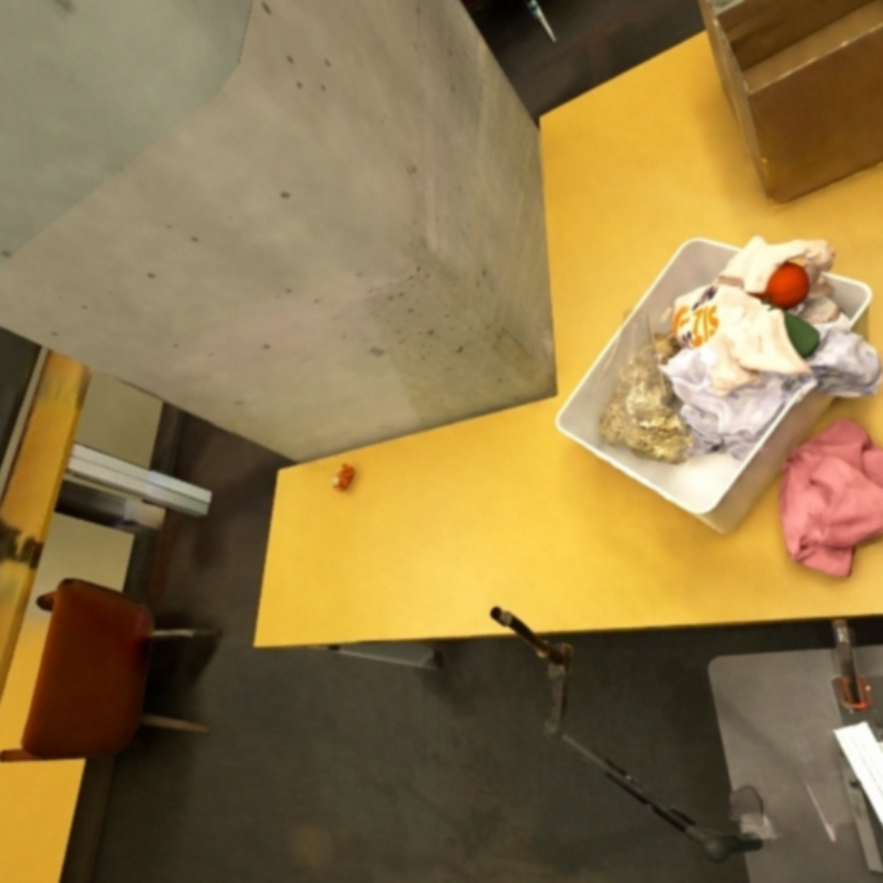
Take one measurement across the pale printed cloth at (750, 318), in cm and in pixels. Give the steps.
Actual size: about 22.5 cm
Opposite edges: (747, 384), (754, 236)
Size in pixels = sqrt((754 - 747)^2 + (384 - 236)^2) = 148 px
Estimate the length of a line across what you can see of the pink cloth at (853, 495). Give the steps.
Actual size: about 17.2 cm
Opposite edges: (815, 436), (879, 534)
Size in pixels = sqrt((879 - 815)^2 + (534 - 436)^2) = 117 px
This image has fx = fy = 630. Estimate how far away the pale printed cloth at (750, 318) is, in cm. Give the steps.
Distance from the camera = focal length * actual size / size in pixels = 630 * 22.5 / 148 = 95.8 cm
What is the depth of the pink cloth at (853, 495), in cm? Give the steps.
Distance from the camera = focal length * actual size / size in pixels = 630 * 17.2 / 117 = 92.6 cm
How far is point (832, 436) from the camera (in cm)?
93.8
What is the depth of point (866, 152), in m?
1.03
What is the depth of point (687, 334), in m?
0.97
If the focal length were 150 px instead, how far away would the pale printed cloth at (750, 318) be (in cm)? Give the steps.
Distance from the camera = focal length * actual size / size in pixels = 150 * 22.5 / 148 = 22.8 cm
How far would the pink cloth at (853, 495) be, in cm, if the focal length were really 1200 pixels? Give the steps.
Distance from the camera = focal length * actual size / size in pixels = 1200 * 17.2 / 117 = 176.4 cm
